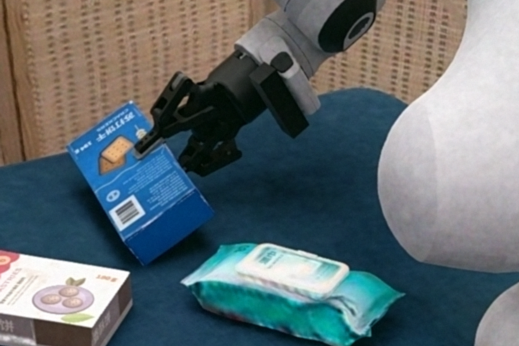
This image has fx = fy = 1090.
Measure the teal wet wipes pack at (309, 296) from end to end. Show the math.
Actual size: about 20.3 cm
Edges: (199, 266), (382, 317)
Size in pixels = sqrt((382 - 199)^2 + (317 - 266)^2) = 190 px
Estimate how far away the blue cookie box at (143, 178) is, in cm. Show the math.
Actual size: about 9.7 cm
Edges: (103, 207), (174, 157)
Size in pixels = sqrt((174 - 103)^2 + (207 - 157)^2) = 87 px
Distance from the camera = focal length * actual size / size in pixels = 1090 * 9.7 / 87 = 121.5 cm
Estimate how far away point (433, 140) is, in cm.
59.1
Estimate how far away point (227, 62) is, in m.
1.248
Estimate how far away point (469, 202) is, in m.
0.589
